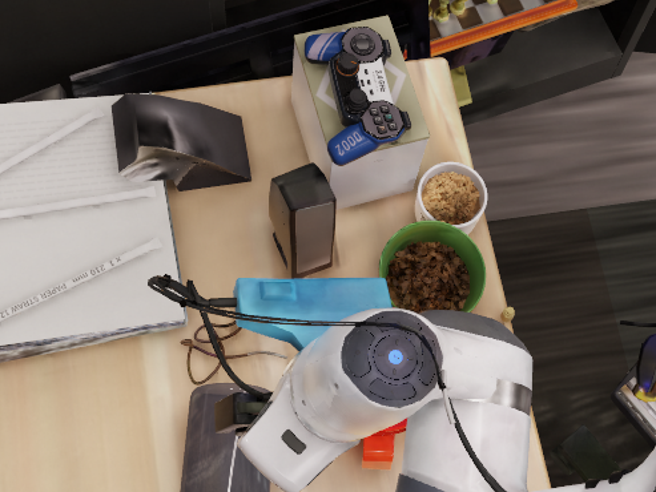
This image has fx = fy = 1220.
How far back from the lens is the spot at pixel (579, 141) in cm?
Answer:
261 cm
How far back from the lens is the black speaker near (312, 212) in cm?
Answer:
129 cm
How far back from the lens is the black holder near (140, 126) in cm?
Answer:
134 cm
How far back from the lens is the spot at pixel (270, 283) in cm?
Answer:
104 cm
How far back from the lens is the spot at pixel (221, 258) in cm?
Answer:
142 cm
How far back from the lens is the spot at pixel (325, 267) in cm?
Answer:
142 cm
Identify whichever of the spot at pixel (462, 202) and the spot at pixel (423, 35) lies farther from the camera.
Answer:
The spot at pixel (423, 35)
